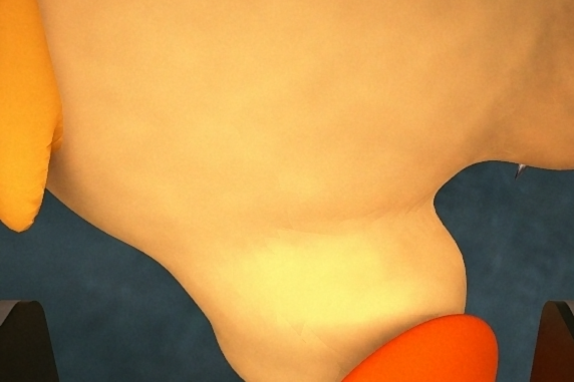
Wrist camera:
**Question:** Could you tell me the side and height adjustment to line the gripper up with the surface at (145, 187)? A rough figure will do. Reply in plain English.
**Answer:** Move 2cm to the left and 2cm up to align with the surface at (145, 187).

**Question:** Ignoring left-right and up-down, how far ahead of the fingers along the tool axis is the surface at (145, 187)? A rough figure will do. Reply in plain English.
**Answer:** 1cm.

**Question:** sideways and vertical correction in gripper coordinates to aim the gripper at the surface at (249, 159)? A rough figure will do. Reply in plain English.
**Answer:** To center the surface at (249, 159) on the tool axis, the gripper moves 1cm to the left and 3cm up.

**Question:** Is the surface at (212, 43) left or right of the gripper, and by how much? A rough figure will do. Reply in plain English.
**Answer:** About 1cm to the left, I think.

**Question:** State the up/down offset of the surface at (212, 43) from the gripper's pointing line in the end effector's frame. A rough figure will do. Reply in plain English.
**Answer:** Jog 4cm up.

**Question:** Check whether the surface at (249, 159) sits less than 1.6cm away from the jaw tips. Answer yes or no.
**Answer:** no

